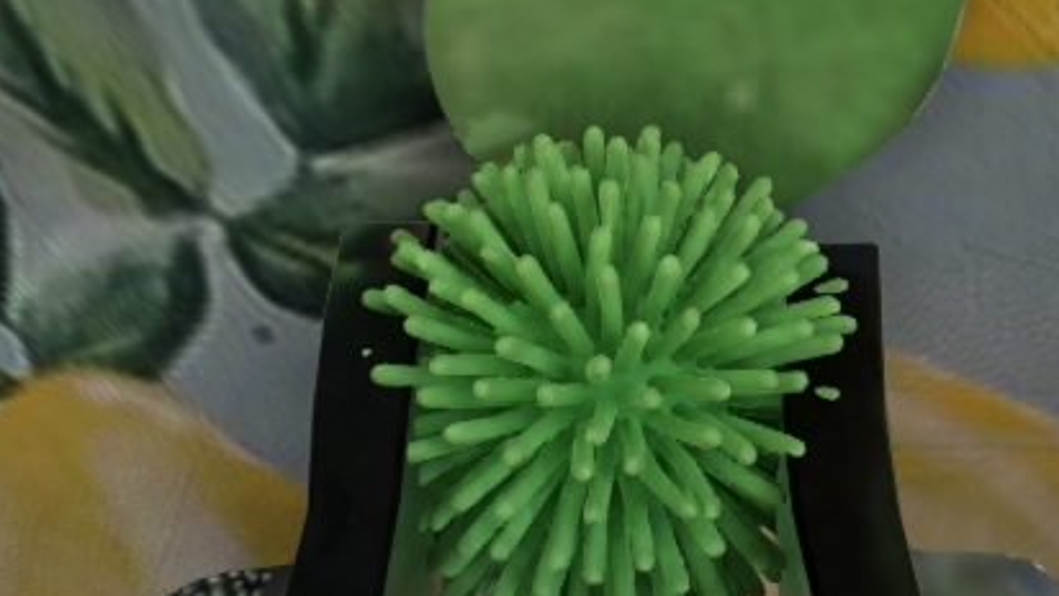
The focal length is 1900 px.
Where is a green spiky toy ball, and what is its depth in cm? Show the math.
Pixel: (669, 353)
Opposite edges: (408, 446), (855, 318)
Size in pixels = √((855 − 408)² + (446 − 318)²) = 465 px
Real size ≈ 3.3 cm
Distance = focal length × real size / size in pixels = 1900 × 3.3 / 465 = 13.5 cm
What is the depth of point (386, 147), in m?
0.158
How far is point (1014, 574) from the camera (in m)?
0.124
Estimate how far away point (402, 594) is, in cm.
12.5
